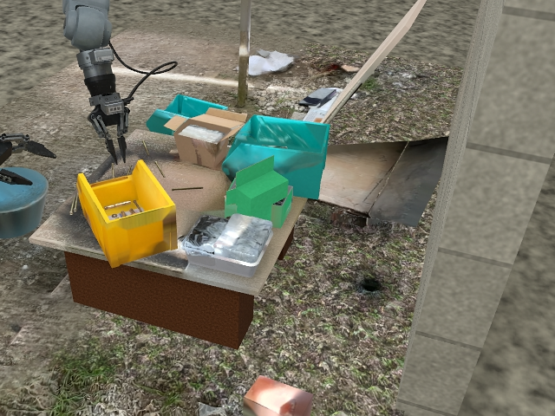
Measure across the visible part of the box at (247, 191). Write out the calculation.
Actual size ≈ 13.5 cm
Endpoints: (226, 203), (280, 174)
Size in pixels = √((280 - 226)² + (203 - 174)²) = 61 px
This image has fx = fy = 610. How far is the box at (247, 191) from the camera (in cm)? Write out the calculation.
Depth = focal length × actual size / size in pixels = 610 × 13.5 / 61 = 135.0 cm
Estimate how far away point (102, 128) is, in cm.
138.9
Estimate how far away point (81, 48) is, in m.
1.34
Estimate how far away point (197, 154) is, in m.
1.56
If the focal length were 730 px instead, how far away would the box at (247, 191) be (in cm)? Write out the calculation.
Depth = focal length × actual size / size in pixels = 730 × 13.5 / 61 = 161.6 cm
